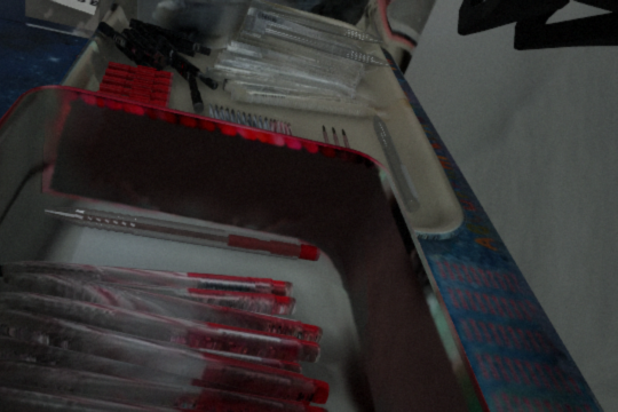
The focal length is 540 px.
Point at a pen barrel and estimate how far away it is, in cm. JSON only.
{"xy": [323, 86], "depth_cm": 45.9}
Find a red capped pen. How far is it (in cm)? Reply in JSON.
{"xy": [126, 221], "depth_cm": 25.9}
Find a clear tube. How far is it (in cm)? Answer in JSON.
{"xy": [407, 199], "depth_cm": 34.5}
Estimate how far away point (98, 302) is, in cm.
21.1
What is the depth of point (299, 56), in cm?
50.6
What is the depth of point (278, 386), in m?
0.195
